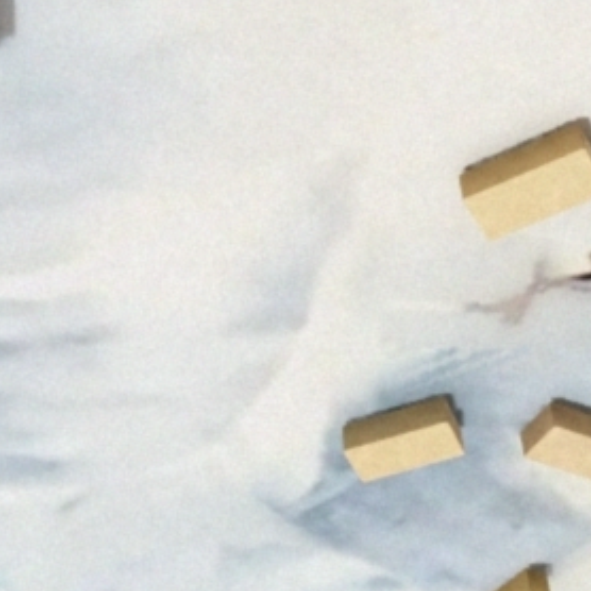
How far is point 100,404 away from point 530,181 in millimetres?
89

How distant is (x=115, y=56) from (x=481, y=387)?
9.3 cm

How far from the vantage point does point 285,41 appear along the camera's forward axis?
185 mm

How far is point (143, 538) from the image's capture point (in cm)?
27.0

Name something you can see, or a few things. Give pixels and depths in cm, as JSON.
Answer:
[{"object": "small tan wooden block", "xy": [532, 194], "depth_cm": 19.8}]

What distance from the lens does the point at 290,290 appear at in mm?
220

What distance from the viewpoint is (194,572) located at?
0.279m

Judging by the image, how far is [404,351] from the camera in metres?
0.232

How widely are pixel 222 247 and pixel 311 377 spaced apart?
0.035 m

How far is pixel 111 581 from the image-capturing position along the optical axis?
280 millimetres

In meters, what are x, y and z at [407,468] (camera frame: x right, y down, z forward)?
(0.020, 0.031, 0.245)

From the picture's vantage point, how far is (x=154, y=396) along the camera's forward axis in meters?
0.239

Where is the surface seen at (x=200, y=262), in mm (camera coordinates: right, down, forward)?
(-15, -5, 215)

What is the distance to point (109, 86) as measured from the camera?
0.190m
